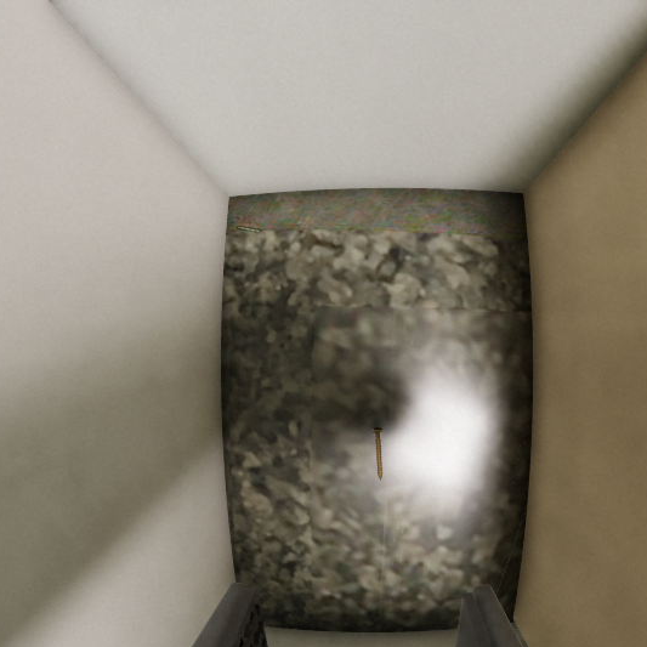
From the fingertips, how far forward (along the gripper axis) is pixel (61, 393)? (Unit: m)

0.023

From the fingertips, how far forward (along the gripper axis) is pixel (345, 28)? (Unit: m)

0.036

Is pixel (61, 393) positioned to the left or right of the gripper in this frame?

left

